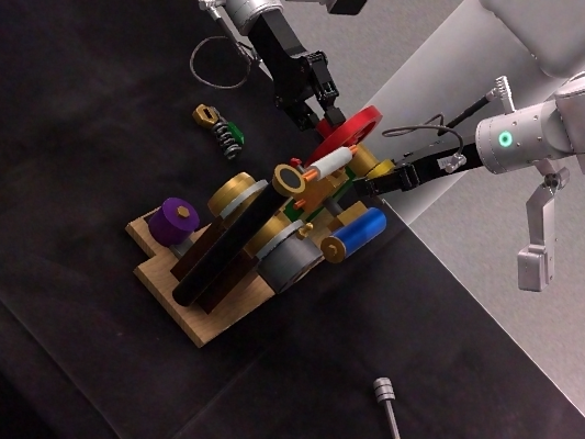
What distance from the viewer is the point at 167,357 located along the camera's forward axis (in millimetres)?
1147

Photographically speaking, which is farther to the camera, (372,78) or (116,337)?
(372,78)

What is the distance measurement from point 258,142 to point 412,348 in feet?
0.957

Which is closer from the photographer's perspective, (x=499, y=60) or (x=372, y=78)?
(x=499, y=60)

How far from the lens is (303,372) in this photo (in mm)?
1237

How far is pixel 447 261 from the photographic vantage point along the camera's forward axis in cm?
284.9

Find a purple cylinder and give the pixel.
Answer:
(180, 218)

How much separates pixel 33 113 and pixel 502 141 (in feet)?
1.510

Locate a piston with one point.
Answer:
(382, 386)

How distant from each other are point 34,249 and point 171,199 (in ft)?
0.489

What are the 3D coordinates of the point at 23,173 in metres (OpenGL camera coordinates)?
(-0.253, 0.043, -1.183)

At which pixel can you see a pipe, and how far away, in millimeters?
(336, 170), 1231 millimeters

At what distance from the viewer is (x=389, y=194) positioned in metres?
1.756

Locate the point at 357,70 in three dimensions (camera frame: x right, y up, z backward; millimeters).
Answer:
(162, 372, -3133)

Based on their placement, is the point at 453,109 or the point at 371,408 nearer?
the point at 371,408

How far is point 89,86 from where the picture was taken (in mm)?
1316

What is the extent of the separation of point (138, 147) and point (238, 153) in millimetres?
122

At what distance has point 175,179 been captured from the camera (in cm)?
130.4

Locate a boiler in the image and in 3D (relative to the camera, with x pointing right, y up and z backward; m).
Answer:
[280,278], at (-0.011, -0.053, -1.137)

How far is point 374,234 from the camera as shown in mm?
1260

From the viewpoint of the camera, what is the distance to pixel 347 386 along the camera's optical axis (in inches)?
49.66
